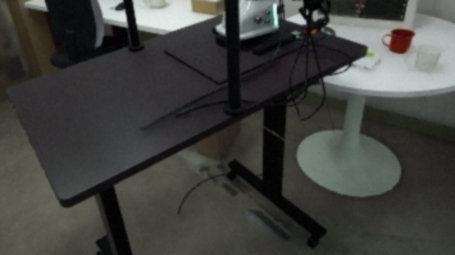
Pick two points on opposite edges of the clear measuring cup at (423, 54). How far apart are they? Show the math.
Real span ~ 10.5 cm
Edge pixels: (416, 69), (428, 44)
Apparent span = sqrt((428 - 416)**2 + (69 - 44)**2) = 28 px
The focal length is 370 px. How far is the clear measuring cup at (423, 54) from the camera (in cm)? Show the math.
Depth = focal length * real span / apparent span = 370 * 10.5 / 28 = 138.8 cm
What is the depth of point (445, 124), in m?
2.118
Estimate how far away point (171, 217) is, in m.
1.869
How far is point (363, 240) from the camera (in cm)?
165.1
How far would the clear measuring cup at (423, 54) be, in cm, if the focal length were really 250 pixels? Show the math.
Depth = focal length * real span / apparent span = 250 * 10.5 / 28 = 93.8 cm
